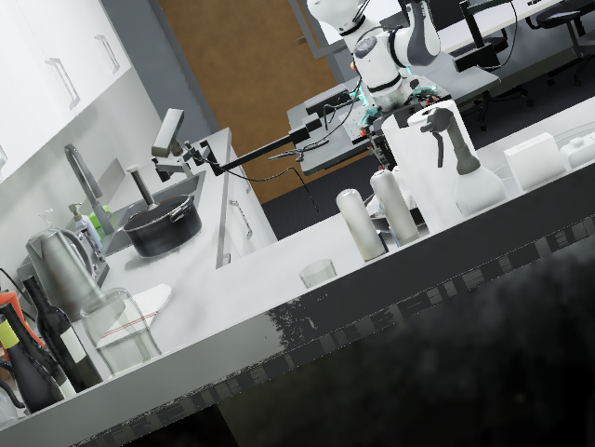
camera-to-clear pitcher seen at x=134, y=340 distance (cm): 206
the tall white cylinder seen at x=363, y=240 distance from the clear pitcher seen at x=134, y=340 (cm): 52
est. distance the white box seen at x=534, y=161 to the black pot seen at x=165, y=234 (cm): 154
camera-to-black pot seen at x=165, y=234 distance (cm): 316
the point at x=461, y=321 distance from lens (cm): 213
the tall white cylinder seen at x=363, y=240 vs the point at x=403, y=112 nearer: tall white cylinder seen at x=363, y=240
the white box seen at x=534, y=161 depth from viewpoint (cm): 192
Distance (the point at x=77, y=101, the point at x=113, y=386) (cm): 170
